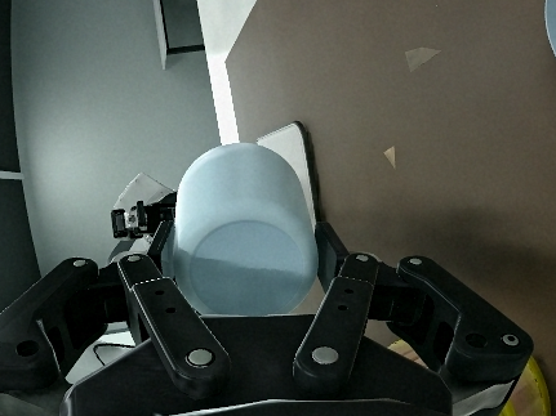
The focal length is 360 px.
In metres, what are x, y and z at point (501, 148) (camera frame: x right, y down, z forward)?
(0.203, -0.047, 0.284)

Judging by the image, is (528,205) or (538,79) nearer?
(538,79)

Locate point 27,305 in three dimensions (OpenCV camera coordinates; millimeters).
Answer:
(-65, 28, 78)

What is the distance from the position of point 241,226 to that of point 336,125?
1.517ft

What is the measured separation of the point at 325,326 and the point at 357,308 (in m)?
0.012

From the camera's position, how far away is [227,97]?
122.1cm

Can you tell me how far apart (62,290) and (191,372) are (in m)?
0.053

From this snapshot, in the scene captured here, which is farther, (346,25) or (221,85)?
(221,85)

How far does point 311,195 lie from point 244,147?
0.477 meters

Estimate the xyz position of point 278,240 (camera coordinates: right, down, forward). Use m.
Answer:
(0.000, 0.012, 0.135)

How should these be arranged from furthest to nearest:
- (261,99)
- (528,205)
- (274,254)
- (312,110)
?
(261,99), (312,110), (528,205), (274,254)

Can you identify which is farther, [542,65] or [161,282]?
[542,65]

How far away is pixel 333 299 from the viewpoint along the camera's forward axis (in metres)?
0.090

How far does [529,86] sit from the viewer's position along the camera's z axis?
237 mm

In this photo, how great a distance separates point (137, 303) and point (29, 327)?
2.9 cm

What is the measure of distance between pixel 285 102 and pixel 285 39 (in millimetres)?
129

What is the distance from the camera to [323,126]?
0.601 m

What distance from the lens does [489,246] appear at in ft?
1.048

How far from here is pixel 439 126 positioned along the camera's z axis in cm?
35.3

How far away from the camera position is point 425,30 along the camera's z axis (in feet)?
1.077

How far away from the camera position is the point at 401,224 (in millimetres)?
455

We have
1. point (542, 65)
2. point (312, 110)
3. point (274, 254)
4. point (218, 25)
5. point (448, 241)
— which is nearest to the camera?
point (274, 254)

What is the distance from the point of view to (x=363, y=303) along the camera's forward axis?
8.9 centimetres
